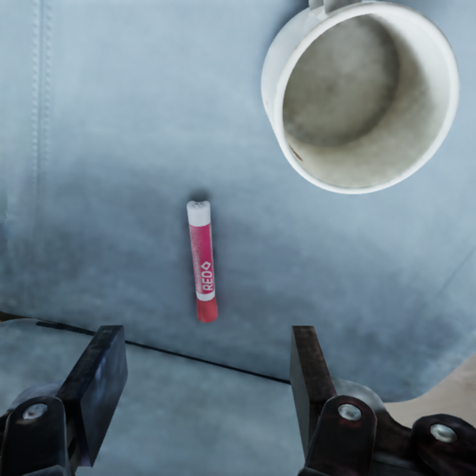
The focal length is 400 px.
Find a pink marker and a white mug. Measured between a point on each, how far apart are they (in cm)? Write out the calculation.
Pink marker: pixel (201, 235), depth ≈ 32.8 cm
White mug: pixel (323, 70), depth ≈ 27.6 cm
Difference across the image ≈ 14.4 cm
Depth difference = 32.8 - 27.6 = 5.2 cm
Straight-line distance = √(difference across the image² + depth difference²) = √(14.4² + 5.2²) = 15.3 cm
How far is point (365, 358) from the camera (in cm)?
40.3
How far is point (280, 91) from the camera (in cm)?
19.0
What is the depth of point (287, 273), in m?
0.36
